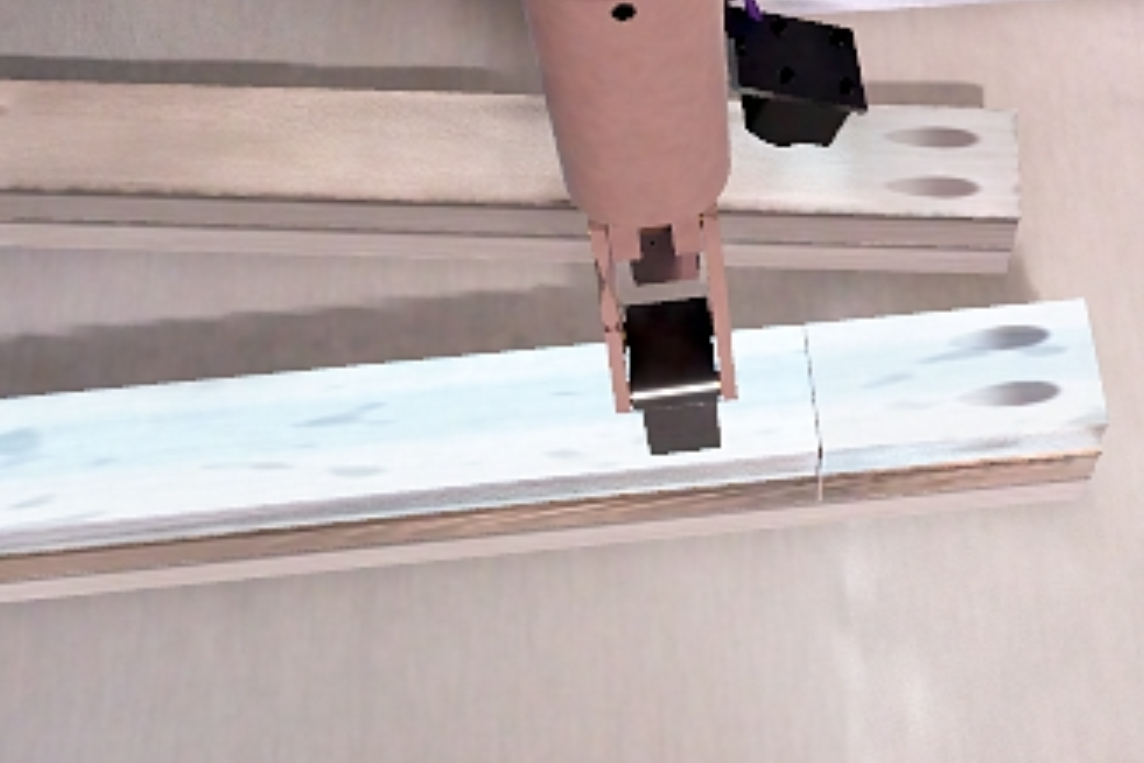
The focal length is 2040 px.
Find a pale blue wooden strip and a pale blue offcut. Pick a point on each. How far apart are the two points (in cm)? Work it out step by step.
Pale blue wooden strip: pixel (131, 481), depth ~ 61.0 cm
Pale blue offcut: pixel (890, 393), depth ~ 62.6 cm
Offset in the image plane ~ 23.0 cm
Depth offset = 62.6 - 61.0 = 1.6 cm
Distance = sqrt(offset in the image plane**2 + depth offset**2) = sqrt(23.0**2 + 1.6**2) = 23.1 cm
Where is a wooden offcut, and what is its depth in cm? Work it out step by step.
Position in the image: (1051, 463)
Edges: (819, 488), (1097, 460)
Apparent size = sqrt((1097 - 819)**2 + (488 - 460)**2) = 279 px
Actual size ~ 8.9 cm
Depth = focal length * actual size / apparent size = 2040 * 8.9 / 279 = 65.1 cm
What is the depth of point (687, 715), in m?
0.644
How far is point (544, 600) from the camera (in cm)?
66.0
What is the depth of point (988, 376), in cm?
62.9
